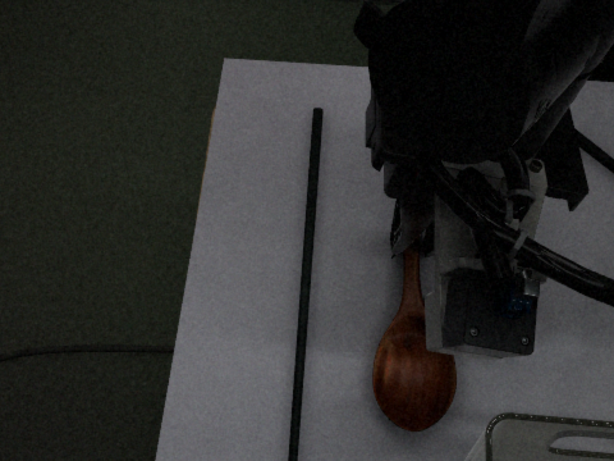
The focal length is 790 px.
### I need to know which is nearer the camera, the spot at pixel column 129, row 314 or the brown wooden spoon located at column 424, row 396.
the brown wooden spoon located at column 424, row 396

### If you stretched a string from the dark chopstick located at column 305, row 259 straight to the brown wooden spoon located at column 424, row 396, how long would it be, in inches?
3.9 inches

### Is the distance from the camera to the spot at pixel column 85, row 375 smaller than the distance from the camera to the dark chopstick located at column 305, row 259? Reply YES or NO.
NO

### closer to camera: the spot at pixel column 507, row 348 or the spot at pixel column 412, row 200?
the spot at pixel column 507, row 348

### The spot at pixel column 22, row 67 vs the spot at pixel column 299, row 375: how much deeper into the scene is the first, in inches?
37.2 inches

